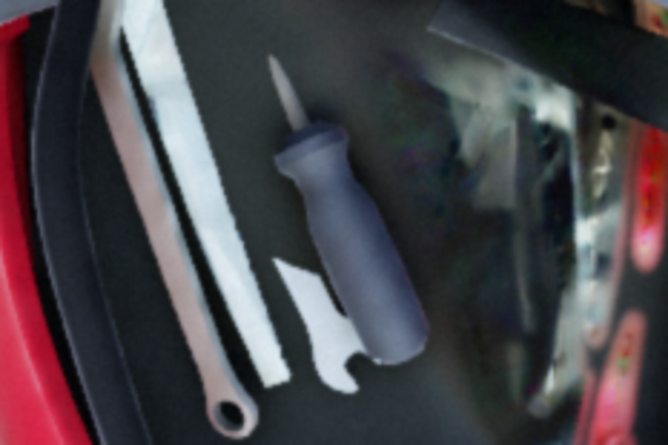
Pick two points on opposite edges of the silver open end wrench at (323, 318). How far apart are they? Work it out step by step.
True size ~ 4.0 cm
Endpoints: (305, 270), (352, 391)
Size in pixels = sqrt((352 - 305)**2 + (391 - 270)**2) = 130 px
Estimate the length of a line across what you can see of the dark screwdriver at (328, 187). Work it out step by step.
True size ~ 9.5 cm
Endpoints: (268, 51), (404, 361)
Size in pixels = sqrt((404 - 268)**2 + (361 - 51)**2) = 339 px
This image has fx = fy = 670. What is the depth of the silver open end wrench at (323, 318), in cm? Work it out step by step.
Depth = focal length * true size / size in pixels = 670 * 4.0 / 130 = 20.6 cm
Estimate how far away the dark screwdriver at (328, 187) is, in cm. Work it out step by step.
Depth = focal length * true size / size in pixels = 670 * 9.5 / 339 = 18.8 cm
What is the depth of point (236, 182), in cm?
18.5
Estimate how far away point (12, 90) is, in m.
0.18
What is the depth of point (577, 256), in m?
0.21
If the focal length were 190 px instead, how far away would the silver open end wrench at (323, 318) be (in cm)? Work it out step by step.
Depth = focal length * true size / size in pixels = 190 * 4.0 / 130 = 5.8 cm
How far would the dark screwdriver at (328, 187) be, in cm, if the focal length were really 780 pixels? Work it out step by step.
Depth = focal length * true size / size in pixels = 780 * 9.5 / 339 = 21.9 cm
